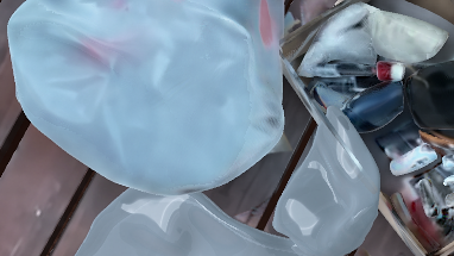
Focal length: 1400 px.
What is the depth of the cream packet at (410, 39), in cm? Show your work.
Real size: about 5.7 cm
Endpoints: (372, 30), (440, 47)
Size in pixels = sqrt((440 - 372)^2 + (47 - 30)^2) = 70 px
Depth = focal length * real size / size in pixels = 1400 * 5.7 / 70 = 114.0 cm
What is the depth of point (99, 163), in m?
1.023
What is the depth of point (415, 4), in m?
1.160
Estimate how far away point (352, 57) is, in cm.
110.6
